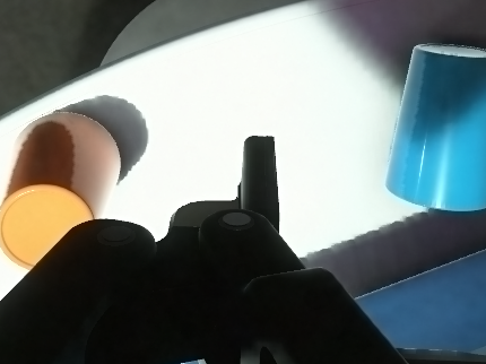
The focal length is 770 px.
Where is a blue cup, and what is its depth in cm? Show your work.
Position in the image: (439, 156)
Endpoints: (438, 209), (456, 45)
Apparent size = sqrt((456 - 438)^2 + (209 - 45)^2) = 165 px
Actual size: about 6.0 cm
Depth = focal length * actual size / apparent size = 770 * 6.0 / 165 = 28.0 cm
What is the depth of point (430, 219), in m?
0.312
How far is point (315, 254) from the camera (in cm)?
31.1
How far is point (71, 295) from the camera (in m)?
0.101
